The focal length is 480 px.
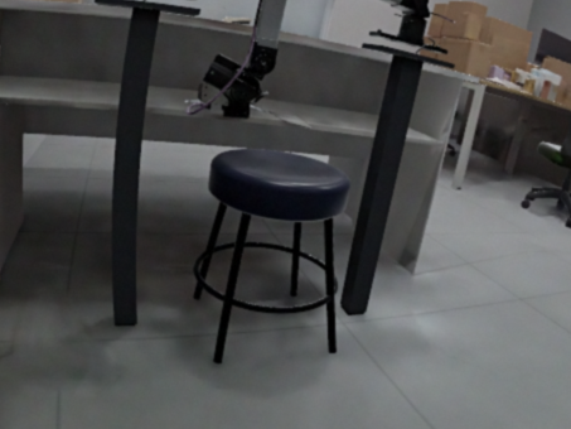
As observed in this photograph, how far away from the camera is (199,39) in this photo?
155.8cm

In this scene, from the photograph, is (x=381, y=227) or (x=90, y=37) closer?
(x=381, y=227)

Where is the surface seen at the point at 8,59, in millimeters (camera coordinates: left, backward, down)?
(953, -1378, -492)

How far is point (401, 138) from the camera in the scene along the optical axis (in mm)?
1138

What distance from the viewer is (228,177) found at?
37.29 inches

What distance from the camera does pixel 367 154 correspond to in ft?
6.294

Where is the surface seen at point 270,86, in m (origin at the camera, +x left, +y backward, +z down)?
(0.065, -1.696, -0.458)

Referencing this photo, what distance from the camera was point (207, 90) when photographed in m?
1.142

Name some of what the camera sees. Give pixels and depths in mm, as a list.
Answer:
- stool [320,198]: 944 mm

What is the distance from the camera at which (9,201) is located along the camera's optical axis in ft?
4.283

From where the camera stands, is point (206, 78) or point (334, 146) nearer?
point (206, 78)

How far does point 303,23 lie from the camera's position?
1.669 m

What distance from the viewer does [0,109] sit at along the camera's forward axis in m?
1.113

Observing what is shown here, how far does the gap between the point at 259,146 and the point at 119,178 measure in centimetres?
85.8

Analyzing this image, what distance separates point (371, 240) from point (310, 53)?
81.8 centimetres

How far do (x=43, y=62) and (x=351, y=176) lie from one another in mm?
1347

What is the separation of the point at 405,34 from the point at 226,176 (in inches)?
21.26
